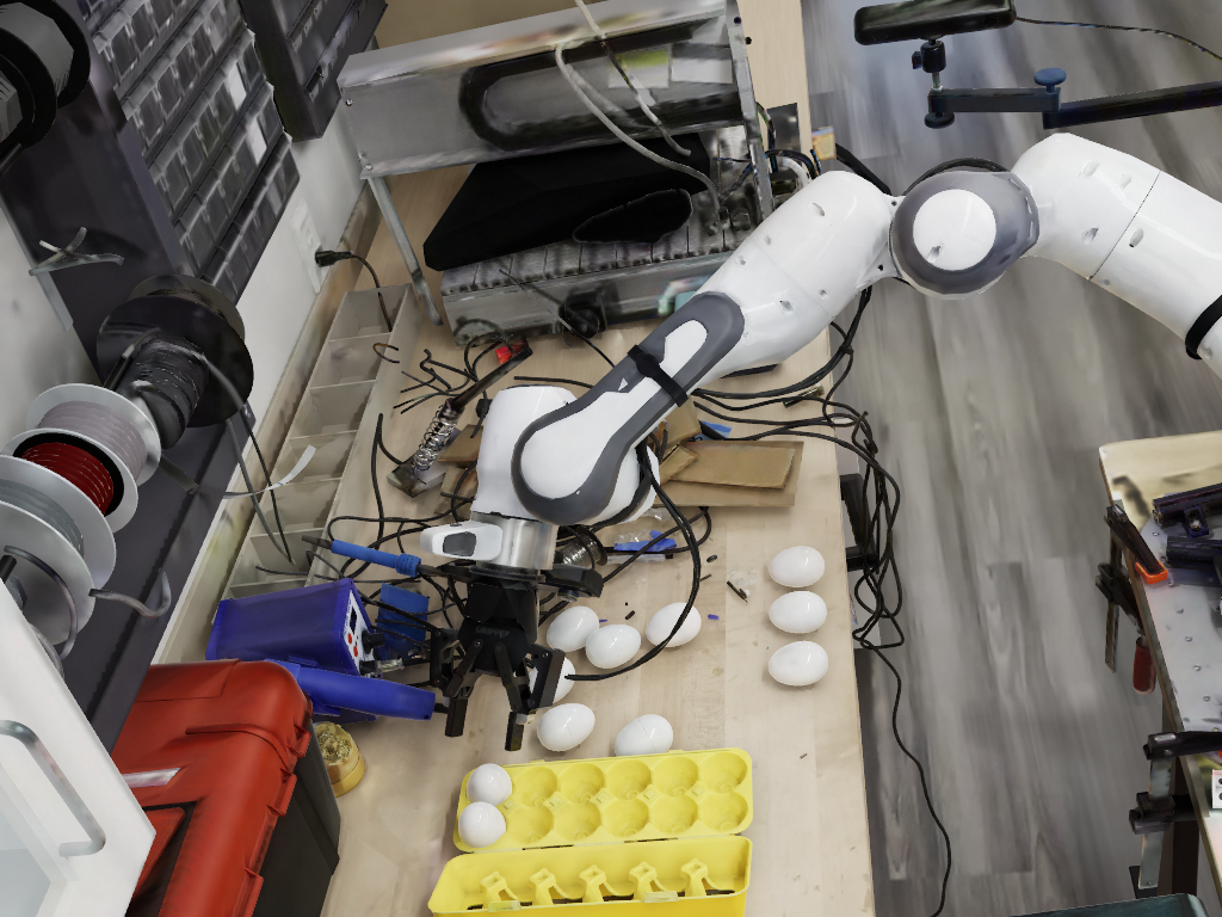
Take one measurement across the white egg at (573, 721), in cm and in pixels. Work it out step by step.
Actual size ≈ 6.2 cm
Edge pixels: (539, 739), (592, 712)
Apparent size = √((592 - 539)² + (739 - 712)²) = 59 px
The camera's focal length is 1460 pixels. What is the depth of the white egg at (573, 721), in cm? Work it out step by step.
Depth = focal length × actual size / apparent size = 1460 × 6.2 / 59 = 153.4 cm
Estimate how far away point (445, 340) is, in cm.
222.0
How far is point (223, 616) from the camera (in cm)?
158.7
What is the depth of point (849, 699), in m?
1.50
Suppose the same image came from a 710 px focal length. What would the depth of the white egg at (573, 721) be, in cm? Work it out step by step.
Depth = focal length × actual size / apparent size = 710 × 6.2 / 59 = 74.6 cm
